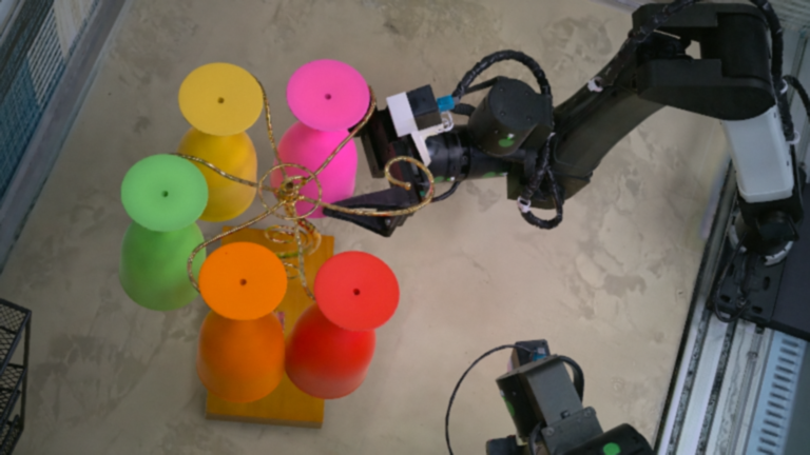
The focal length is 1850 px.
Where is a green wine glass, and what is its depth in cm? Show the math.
Location: (174, 190)
Edge pixels: (125, 231), (201, 233)
Span in the image = √((201 - 125)² + (233 - 231)²) = 76 px
Physical span ≈ 6.9 cm
Depth = focal length × physical span / span in the image = 1850 × 6.9 / 76 = 168.0 cm
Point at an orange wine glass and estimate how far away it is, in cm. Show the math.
Location: (229, 332)
Edge pixels: (202, 321), (280, 322)
Span in the image = √((280 - 202)² + (322 - 321)²) = 78 px
Physical span ≈ 7.0 cm
Depth = focal length × physical span / span in the image = 1850 × 7.0 / 78 = 166.0 cm
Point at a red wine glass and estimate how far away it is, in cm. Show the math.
Location: (362, 293)
Edge pixels: (305, 308), (376, 341)
Span in the image = √((376 - 305)² + (341 - 308)²) = 78 px
Physical span ≈ 7.1 cm
Depth = focal length × physical span / span in the image = 1850 × 7.1 / 78 = 168.4 cm
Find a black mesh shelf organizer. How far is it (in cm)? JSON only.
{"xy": [25, 368], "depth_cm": 161.8}
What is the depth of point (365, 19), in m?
2.122
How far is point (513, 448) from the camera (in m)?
1.652
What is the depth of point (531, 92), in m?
1.796
